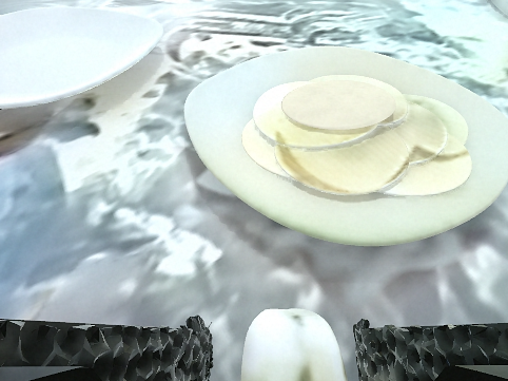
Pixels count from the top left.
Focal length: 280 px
Q1. Compute the displacement from the fingertips to the dumpling wrapper at (342,107) in the end-effector frame. I need it in cm.
A1. right 4.2 centimetres, up 11.1 centimetres, forward 8.0 centimetres

Q2. Are the gripper and the white plate at (330,214) aligned to within 2 centimetres? (Y/N)
A2. N

Q3. Out of the empty white plate at (42,69) and the point at (271,134), which is closer to the end effector?
A3. the point at (271,134)

Q4. Is the gripper's aim off the point at (440,231) by no more than 3 centimetres? (Y/N)
A4. N

Q5. Camera view: the point at (3,43) left or right of the gripper?
A5. left

